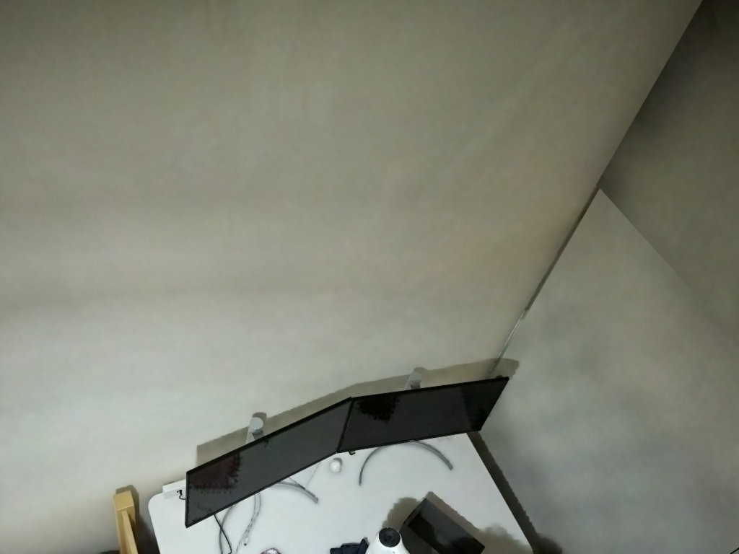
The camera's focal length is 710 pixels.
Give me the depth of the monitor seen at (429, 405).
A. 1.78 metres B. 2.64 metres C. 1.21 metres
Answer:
B. 2.64 metres
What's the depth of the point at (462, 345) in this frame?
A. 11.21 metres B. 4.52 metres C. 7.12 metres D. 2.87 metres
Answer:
D. 2.87 metres
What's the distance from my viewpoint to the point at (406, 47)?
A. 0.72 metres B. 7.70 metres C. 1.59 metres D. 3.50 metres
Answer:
C. 1.59 metres
